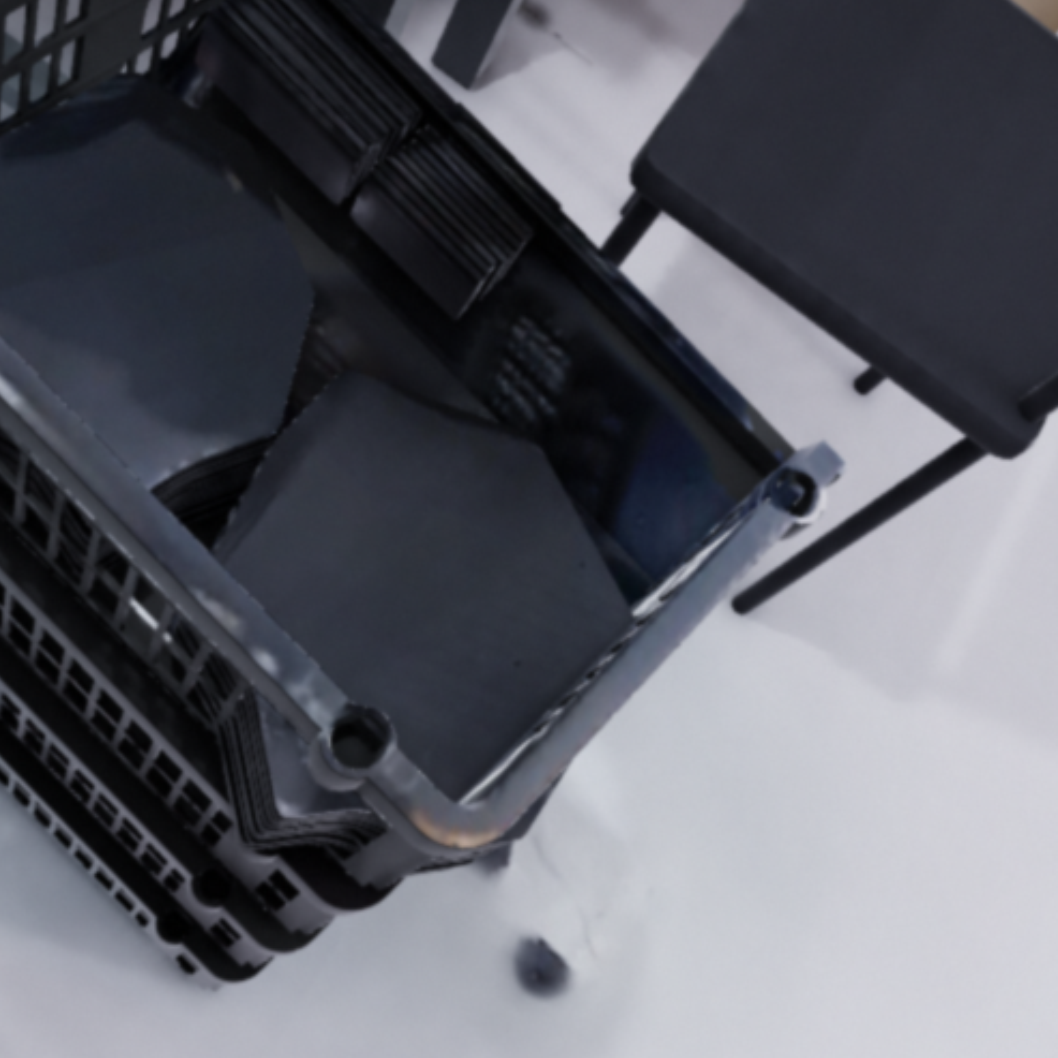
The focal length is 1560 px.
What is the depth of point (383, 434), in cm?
76.6
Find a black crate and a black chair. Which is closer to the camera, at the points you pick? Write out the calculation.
Black crate: pixel (664, 434), depth ≈ 88.6 cm
Black chair: pixel (857, 149), depth ≈ 119.4 cm
Depths: 88.6 < 119.4
Answer: black crate
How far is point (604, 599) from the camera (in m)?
0.777
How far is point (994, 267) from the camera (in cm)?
120.3
